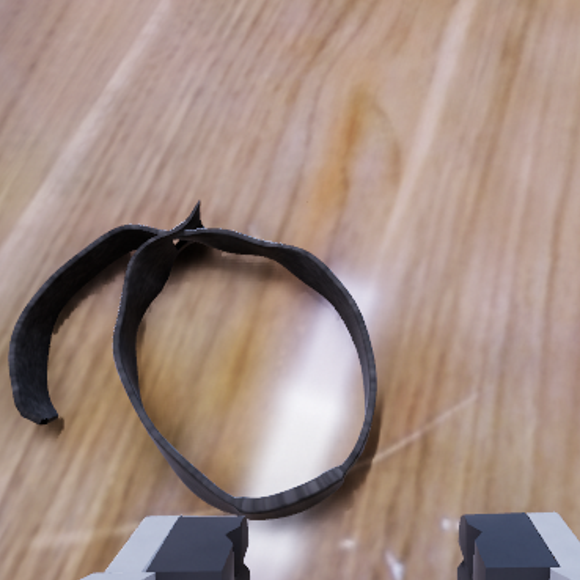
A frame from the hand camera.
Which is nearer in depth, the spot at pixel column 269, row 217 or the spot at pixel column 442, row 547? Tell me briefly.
The spot at pixel column 442, row 547, it seems.
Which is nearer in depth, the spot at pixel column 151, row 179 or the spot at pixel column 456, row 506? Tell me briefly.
The spot at pixel column 456, row 506, it seems.
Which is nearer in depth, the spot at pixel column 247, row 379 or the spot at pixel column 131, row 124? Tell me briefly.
The spot at pixel column 247, row 379, it seems.
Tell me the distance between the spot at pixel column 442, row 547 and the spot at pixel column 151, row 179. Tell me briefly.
About 13.7cm, straight-line.
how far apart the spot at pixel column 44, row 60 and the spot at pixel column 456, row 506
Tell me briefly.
Best guess: 20.1cm.
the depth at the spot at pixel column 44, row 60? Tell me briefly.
Its depth is about 21.9cm.
